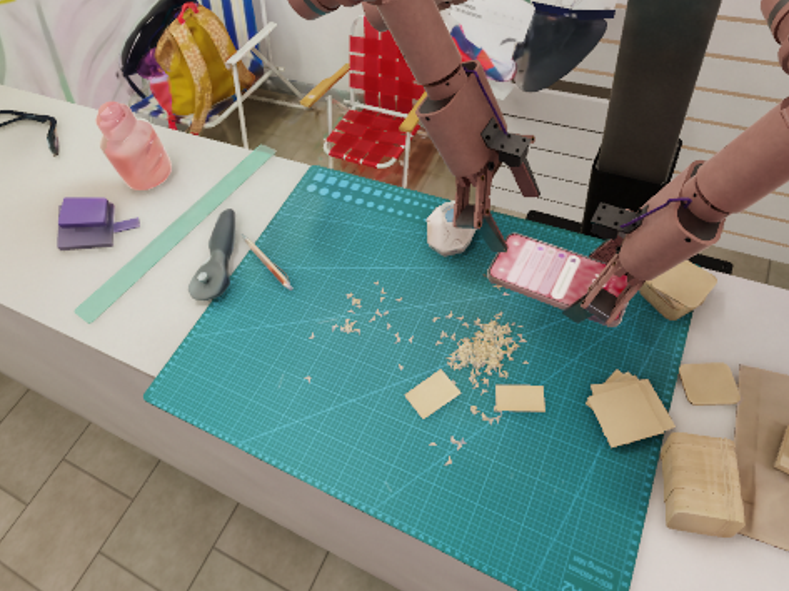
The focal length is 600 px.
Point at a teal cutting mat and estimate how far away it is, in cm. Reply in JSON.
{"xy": [581, 498], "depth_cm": 64.1}
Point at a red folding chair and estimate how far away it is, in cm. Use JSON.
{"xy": [394, 89], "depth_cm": 233.9}
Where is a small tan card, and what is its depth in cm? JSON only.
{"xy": [512, 396], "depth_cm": 71.8}
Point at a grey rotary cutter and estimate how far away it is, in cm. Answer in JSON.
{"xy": [216, 284], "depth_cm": 87.1}
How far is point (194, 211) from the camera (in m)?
0.996
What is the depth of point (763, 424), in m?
0.658
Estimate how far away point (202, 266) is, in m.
0.896
